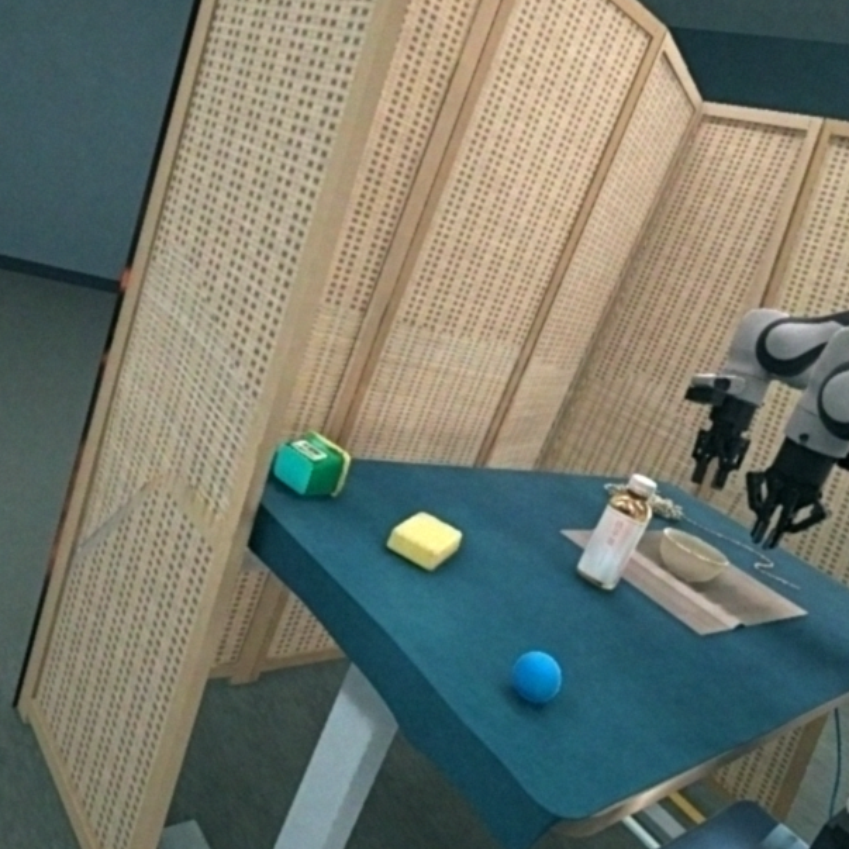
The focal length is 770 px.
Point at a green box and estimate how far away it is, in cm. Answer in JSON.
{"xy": [310, 459], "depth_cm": 106.9}
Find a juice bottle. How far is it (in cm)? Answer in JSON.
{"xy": [624, 508], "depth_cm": 114.9}
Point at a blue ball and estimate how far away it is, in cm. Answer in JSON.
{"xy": [538, 676], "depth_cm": 78.4}
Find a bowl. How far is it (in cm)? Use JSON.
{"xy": [690, 568], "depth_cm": 132.3}
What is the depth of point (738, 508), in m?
2.046
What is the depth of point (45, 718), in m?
1.398
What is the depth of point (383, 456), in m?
1.774
